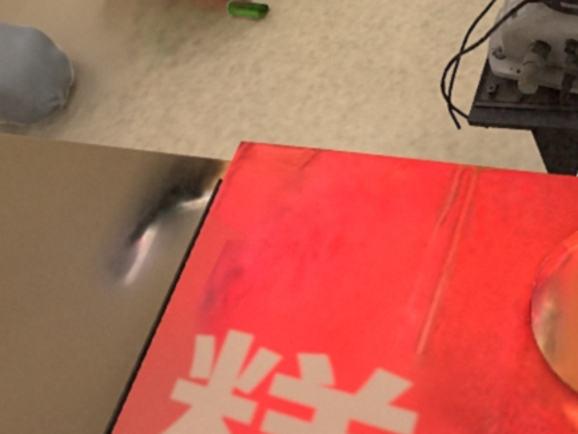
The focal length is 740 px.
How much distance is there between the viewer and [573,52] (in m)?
0.80

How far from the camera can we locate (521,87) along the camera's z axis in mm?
825

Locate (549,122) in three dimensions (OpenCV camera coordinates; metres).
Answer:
(0.319, -0.116, 0.868)

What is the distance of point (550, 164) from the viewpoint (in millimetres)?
1052

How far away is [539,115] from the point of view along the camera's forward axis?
0.88 m

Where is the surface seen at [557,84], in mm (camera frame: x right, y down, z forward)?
(323, -159, 849)

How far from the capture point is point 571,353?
55.0 cm

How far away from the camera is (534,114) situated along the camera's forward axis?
0.88 metres

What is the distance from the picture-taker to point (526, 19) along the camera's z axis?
0.82 m

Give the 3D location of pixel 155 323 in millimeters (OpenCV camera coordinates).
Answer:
(-145, 117, 847)

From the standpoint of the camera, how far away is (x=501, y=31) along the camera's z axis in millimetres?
867

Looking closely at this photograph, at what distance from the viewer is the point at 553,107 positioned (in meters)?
0.87
